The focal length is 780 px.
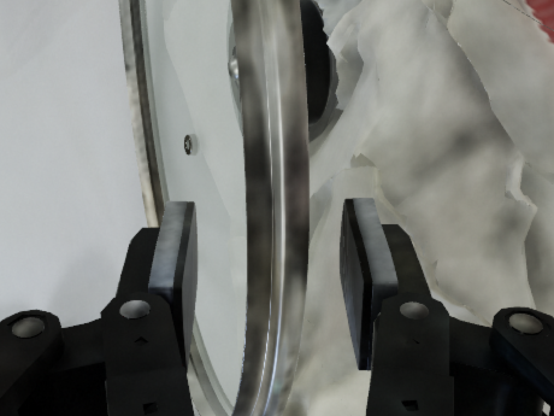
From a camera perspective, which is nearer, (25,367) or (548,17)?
(25,367)

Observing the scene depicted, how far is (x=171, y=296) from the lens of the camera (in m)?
0.146

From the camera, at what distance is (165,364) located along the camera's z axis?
12.6 centimetres

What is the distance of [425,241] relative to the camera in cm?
18.7

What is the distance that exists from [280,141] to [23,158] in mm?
426

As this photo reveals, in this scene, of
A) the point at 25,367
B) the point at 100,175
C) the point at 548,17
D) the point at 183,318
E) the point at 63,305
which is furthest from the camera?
the point at 63,305

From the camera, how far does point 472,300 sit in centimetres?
18.3

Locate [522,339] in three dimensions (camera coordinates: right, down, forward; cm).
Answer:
(4.1, 2.2, 13.1)

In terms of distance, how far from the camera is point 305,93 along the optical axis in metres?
0.148

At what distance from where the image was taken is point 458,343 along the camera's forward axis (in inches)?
5.49

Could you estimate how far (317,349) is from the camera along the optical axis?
24.5 centimetres

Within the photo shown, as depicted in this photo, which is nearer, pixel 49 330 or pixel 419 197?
pixel 49 330

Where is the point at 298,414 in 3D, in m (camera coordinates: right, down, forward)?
(0.007, 0.067, 0.253)

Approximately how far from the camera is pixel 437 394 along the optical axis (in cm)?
11.5

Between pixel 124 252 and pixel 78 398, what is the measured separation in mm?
297

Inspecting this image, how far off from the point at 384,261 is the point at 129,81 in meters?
0.251

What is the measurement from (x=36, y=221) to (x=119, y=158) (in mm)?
136

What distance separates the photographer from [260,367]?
0.184 m

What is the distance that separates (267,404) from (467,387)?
0.065 meters

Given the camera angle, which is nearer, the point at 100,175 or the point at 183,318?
the point at 183,318

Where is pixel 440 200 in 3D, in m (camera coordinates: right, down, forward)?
(0.040, -0.002, 0.192)

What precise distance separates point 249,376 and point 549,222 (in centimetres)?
8.5

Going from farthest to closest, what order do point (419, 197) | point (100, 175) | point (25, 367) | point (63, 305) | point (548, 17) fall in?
point (63, 305) > point (100, 175) > point (419, 197) > point (548, 17) > point (25, 367)
